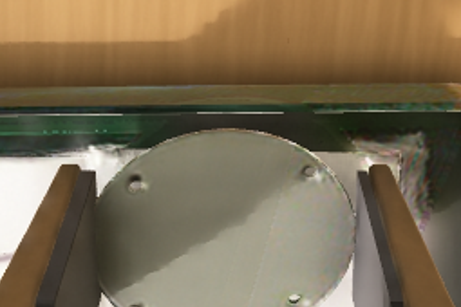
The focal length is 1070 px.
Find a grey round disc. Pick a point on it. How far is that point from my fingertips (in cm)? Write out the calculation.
Where the fingertips would meet: pixel (225, 232), depth ≈ 21.7 cm
Grey round disc: pixel (217, 230), depth ≈ 21.0 cm
Forward = object depth - fingertip depth = 21.0 - 21.7 = -0.7 cm
Right of the fingertips ≈ -0.1 cm
Down from the fingertips ≈ -0.1 cm
Distance = √(forward² + right² + down²) = √((-0.7)² + (-0.1)² + (-0.1)²) = 0.7 cm
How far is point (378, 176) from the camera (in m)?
0.206
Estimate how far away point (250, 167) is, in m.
0.203
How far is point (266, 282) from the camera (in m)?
0.217
